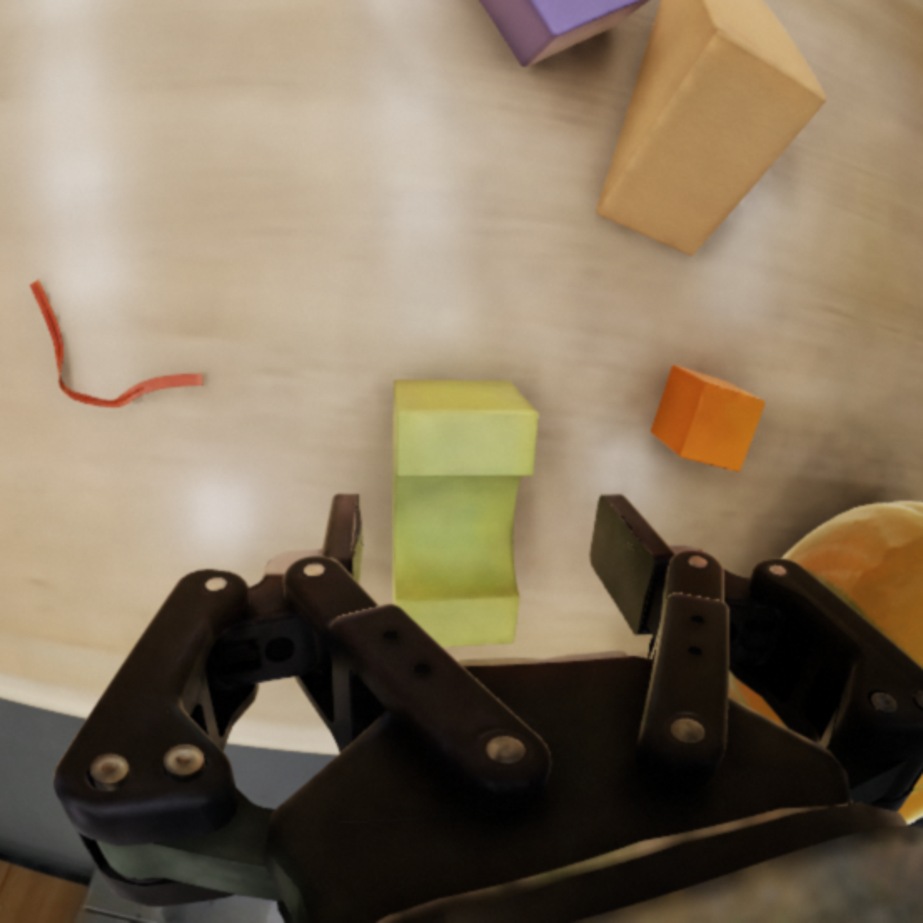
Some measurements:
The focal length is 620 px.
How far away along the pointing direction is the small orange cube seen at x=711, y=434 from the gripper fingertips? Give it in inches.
0.5 inches
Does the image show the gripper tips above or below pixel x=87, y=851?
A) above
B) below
A
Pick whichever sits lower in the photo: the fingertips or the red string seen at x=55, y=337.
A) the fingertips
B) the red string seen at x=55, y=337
A
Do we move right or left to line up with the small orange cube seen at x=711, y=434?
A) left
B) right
B
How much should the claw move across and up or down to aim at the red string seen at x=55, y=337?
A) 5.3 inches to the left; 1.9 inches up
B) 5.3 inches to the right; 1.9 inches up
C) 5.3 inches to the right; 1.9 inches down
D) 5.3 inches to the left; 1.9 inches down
A
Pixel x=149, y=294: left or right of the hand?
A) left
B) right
A
